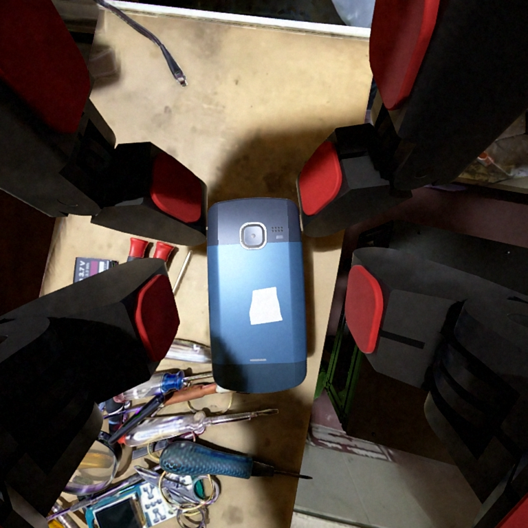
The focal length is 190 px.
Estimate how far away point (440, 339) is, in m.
0.06
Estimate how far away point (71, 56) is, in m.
0.06
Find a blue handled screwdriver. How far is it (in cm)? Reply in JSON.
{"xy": [186, 464], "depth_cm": 16.3}
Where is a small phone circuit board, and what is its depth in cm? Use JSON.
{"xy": [135, 501], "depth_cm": 17.6}
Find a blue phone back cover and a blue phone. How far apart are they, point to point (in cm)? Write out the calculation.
Blue phone back cover: at (256, 295), depth ≈ 11.3 cm
Blue phone: at (234, 223), depth ≈ 11.5 cm
Offset across the image ≈ 4.4 cm
Depth offset = 11.5 − 11.3 = 0.2 cm
Straight-line distance = √(offset across the image² + depth offset²) = √(4.4² + 0.2²) = 4.4 cm
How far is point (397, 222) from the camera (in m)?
0.45
